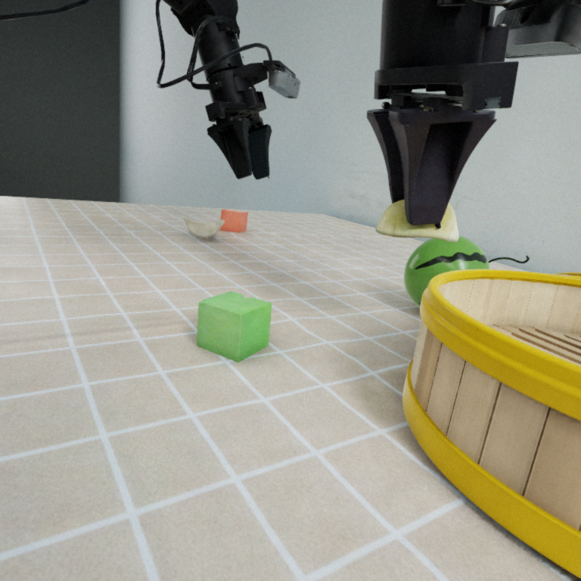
The span of the green block at <244, 332> from edge to edge is 4.7cm.
The straight-line distance between the green block at <244, 332> and the white dumpling at <204, 233> is 38.2cm.
